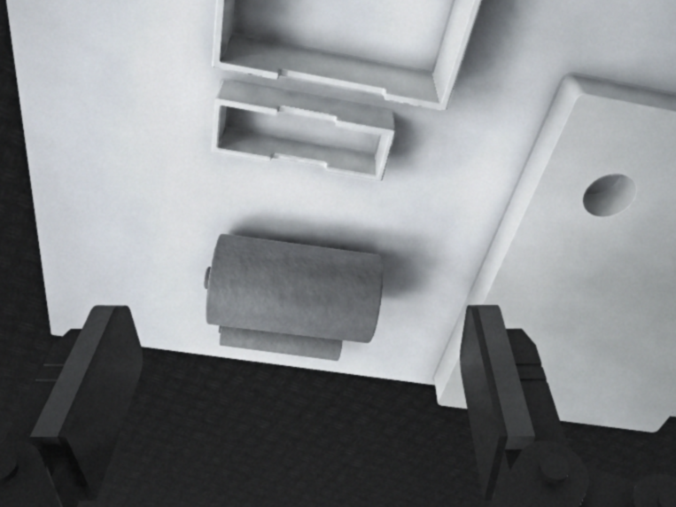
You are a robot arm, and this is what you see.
At what distance from the camera does pixel column 97, row 27 appear?
183 millimeters

Any idea how far pixel column 165, row 277 is from the thick grey cylinder at column 338, row 308?
77 millimeters

How much more remote from the camera is pixel column 623, row 471 than the thick grey cylinder at column 338, row 308?
127 millimeters

i need the depth for pixel column 107, row 234
232 millimeters

I'd like the distance from the camera to pixel column 267, row 55.
176 millimeters

distance pixel column 267, row 55 and pixel column 563, row 201
106 millimeters

Please identify which of pixel column 154, row 455 and pixel column 165, row 277 is nearest the camera.
Pixel column 165, row 277

